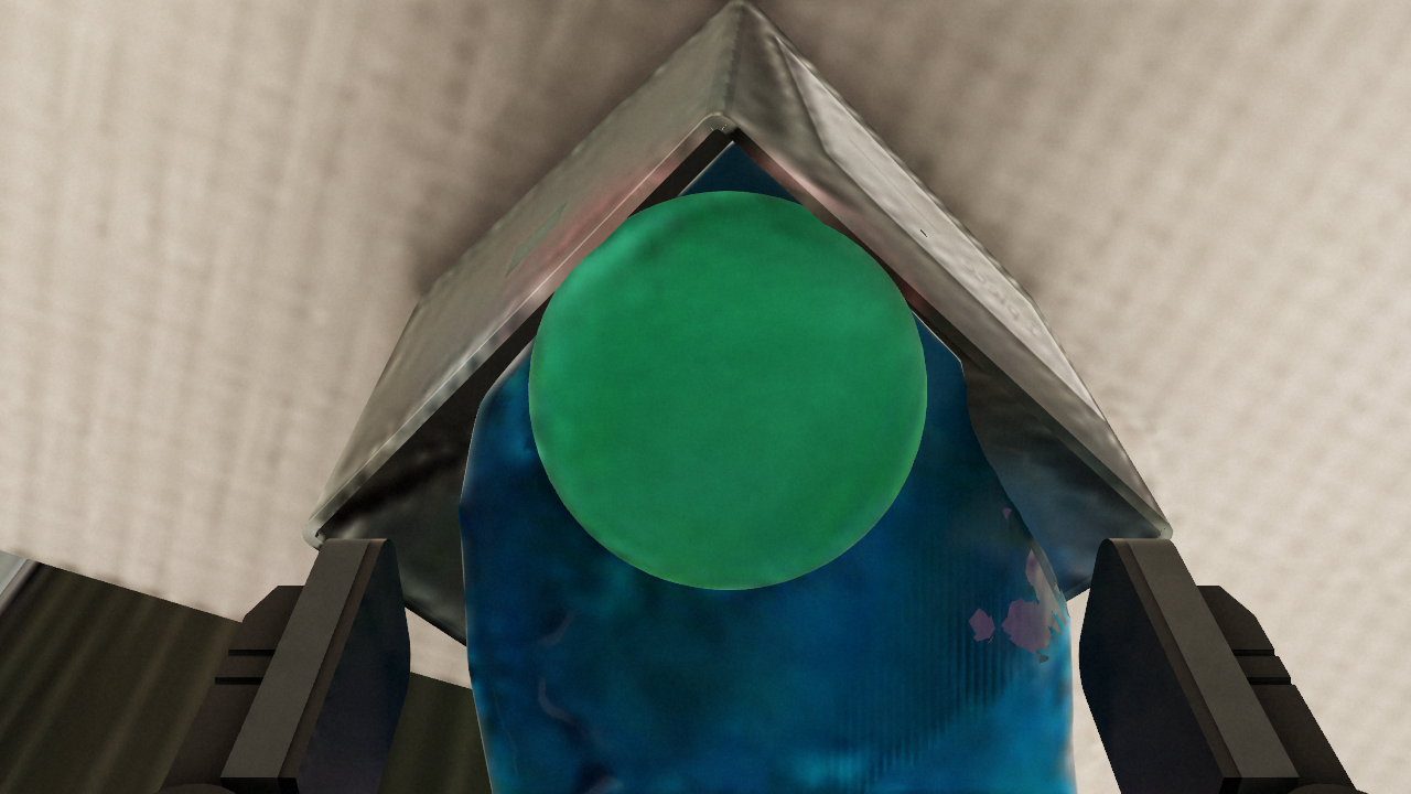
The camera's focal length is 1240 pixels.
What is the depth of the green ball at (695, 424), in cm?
17.9
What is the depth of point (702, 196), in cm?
18.3
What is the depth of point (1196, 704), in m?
0.115
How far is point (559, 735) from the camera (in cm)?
20.3
